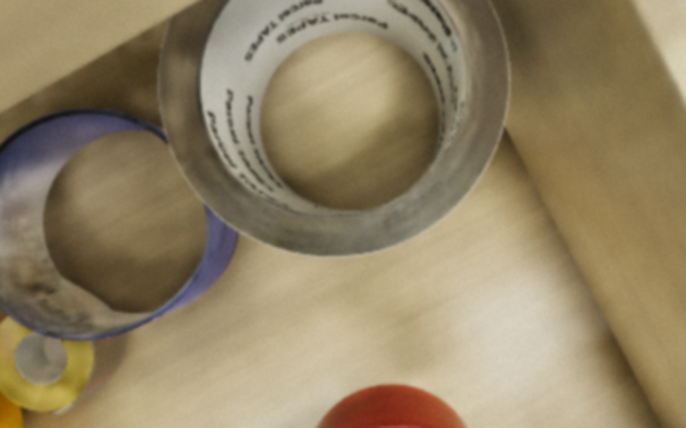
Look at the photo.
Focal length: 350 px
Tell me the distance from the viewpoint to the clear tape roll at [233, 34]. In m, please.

0.116m

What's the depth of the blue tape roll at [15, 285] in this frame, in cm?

14.7cm

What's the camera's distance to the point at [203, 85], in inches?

4.3in

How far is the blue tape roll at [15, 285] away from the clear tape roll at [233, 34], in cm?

12.5cm

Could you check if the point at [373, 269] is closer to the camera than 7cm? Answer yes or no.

no

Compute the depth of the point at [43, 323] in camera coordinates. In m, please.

0.140m

